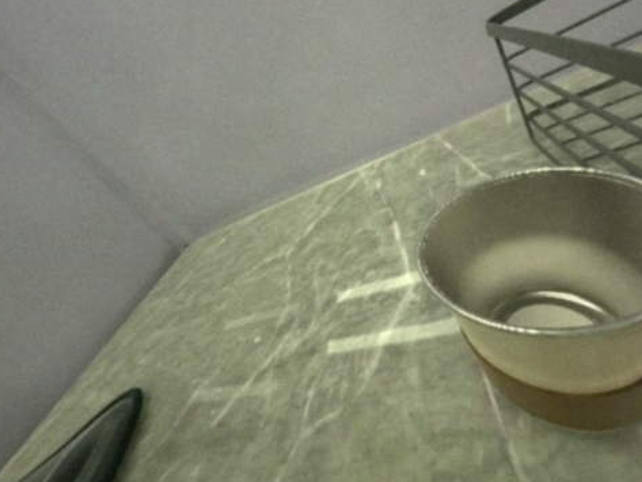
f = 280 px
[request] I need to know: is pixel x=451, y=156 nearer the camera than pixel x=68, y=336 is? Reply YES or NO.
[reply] YES.
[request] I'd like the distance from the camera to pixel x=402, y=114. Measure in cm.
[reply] 38.6 centimeters.
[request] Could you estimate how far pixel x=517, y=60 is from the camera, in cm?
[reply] 31.0 centimeters.
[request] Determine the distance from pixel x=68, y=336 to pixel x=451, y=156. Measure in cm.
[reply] 60.9 centimeters.
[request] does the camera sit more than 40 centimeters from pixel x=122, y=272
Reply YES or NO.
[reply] YES.
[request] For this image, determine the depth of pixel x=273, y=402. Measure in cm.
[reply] 21.0 centimeters.
